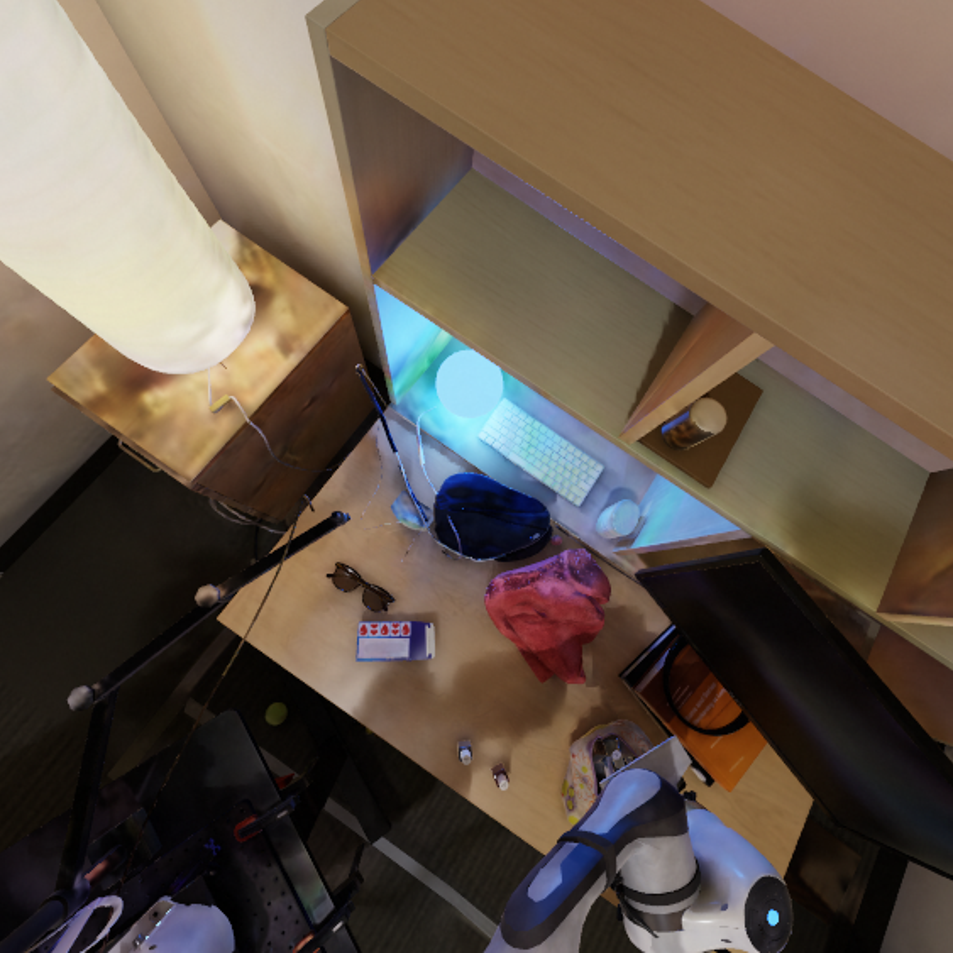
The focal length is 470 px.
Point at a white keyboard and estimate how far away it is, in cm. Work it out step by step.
Location: (506, 422)
Opposite edges: (489, 417), (591, 487)
Size in the image = sqrt((591 - 489)^2 + (487 - 417)^2) = 124 px
Real size: about 28.1 cm
Depth = focal length * real size / size in the image = 470 * 28.1 / 124 = 106.5 cm
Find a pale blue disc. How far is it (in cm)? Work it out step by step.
Location: (456, 381)
Opposite edges: (436, 384), (502, 384)
Size in the image = 502 - 436 = 66 px
Real size: about 13.7 cm
Depth = focal length * real size / size in the image = 470 * 13.7 / 66 = 97.6 cm
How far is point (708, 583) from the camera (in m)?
0.714
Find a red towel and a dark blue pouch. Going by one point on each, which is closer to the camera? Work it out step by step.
Red towel: at (557, 616), depth: about 89.6 cm
Dark blue pouch: at (503, 510), depth: about 99.0 cm
Depths: 89.6 < 99.0
Closer to the camera: red towel
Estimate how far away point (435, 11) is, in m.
0.352
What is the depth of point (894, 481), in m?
0.626
